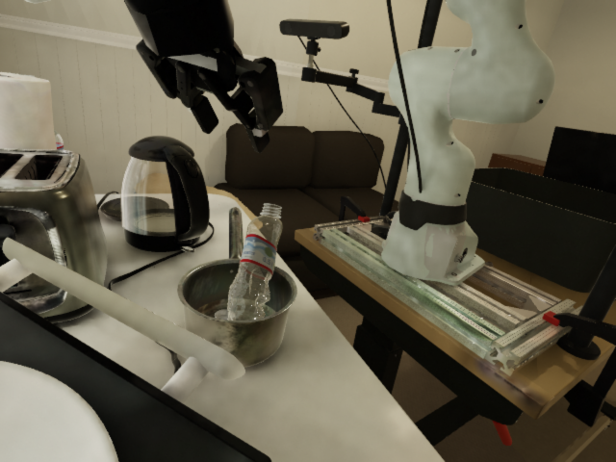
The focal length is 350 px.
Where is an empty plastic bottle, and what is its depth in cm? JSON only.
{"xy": [256, 270], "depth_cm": 47.2}
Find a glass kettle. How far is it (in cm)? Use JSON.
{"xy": [148, 197], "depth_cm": 63.4}
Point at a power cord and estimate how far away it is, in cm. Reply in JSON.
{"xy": [142, 269], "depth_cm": 60.8}
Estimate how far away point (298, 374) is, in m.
0.440
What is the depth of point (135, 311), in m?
0.191
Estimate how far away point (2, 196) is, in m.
0.388
